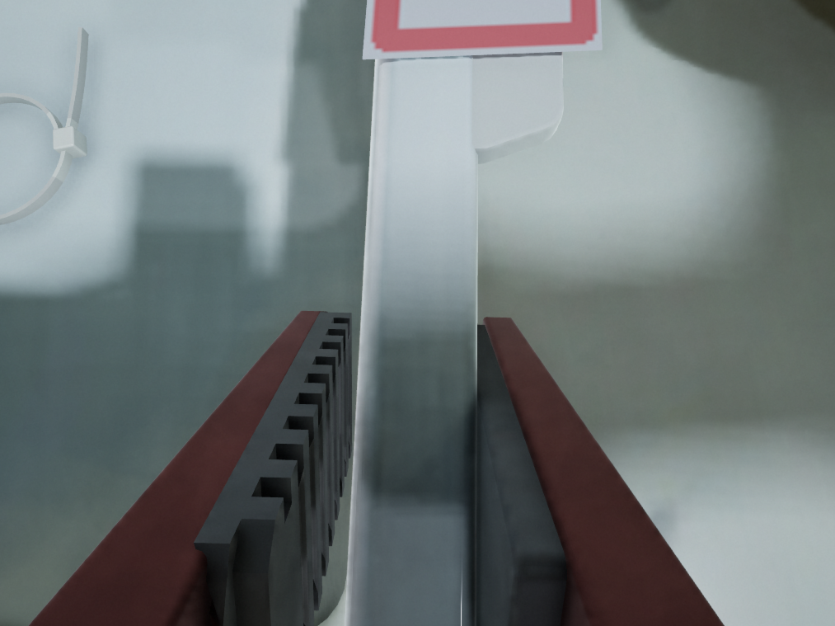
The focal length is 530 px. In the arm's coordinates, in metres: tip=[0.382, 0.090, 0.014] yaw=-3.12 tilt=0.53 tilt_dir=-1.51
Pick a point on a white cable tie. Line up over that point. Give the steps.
White cable tie: pixel (68, 150)
Where the gripper would land: (411, 402)
Gap right in the picture: about -0.091 m
Gap up in the picture: about 0.060 m
Picture right, in the arm's axes = (cos(yaw), sin(yaw)) = (cos(-3.12), sin(-3.12)) = (-1.000, -0.022)
Picture up, in the arm's axes = (-sin(yaw), cos(yaw)) = (0.022, -1.000)
Move = gap right * picture right + gap up * picture up = -0.091 * (-1.000, -0.022) + 0.060 * (0.022, -1.000) = (0.092, -0.058) m
New position = tip + move = (0.382, 0.090) + (0.092, -0.058) = (0.474, 0.032) m
Length of the move = sqrt(0.092^2 + (-0.058)^2) = 0.109 m
Lined up already (within 0.02 m)? 0.109 >= 0.02, so no
